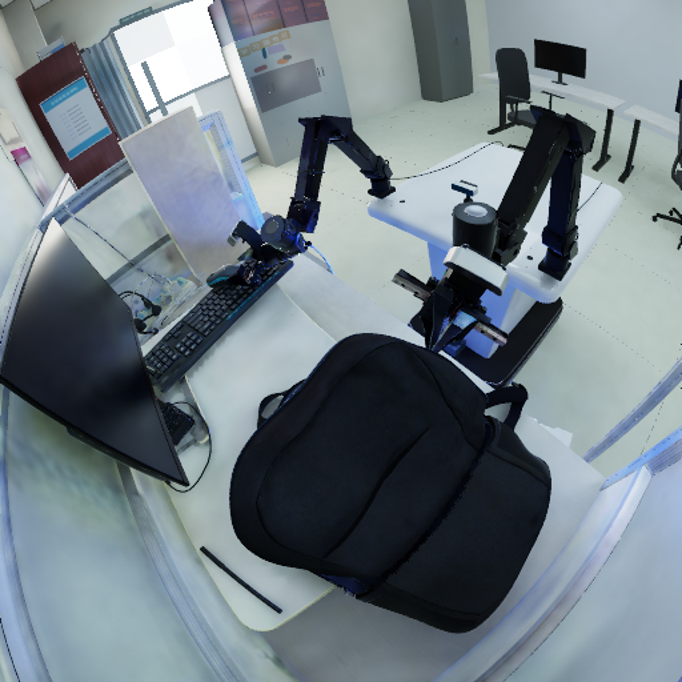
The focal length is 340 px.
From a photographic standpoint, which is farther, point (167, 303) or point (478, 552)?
point (167, 303)

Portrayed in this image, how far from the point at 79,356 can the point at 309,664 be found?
0.58 m

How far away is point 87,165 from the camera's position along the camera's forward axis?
155.1 centimetres

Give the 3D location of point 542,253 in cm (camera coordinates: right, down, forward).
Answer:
(53.9, -23.3, 77.5)

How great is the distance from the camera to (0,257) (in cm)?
44.6

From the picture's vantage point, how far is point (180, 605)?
1.045 ft

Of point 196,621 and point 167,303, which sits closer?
point 196,621

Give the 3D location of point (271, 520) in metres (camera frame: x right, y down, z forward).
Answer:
(-0.066, 0.169, 0.285)

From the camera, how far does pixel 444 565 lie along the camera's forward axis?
33.4cm

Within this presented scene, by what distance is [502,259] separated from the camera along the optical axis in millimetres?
448

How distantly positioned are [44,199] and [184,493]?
4.171 ft

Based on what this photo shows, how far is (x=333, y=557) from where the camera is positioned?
310mm

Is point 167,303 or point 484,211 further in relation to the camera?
point 167,303

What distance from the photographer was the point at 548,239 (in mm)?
618

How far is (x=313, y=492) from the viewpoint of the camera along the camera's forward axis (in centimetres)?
31.3

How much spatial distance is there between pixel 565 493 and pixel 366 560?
0.37 m

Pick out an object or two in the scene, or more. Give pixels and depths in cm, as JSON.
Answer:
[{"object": "black monitor", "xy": [81, 364], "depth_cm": 36.6}]

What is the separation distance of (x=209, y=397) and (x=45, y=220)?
0.70m
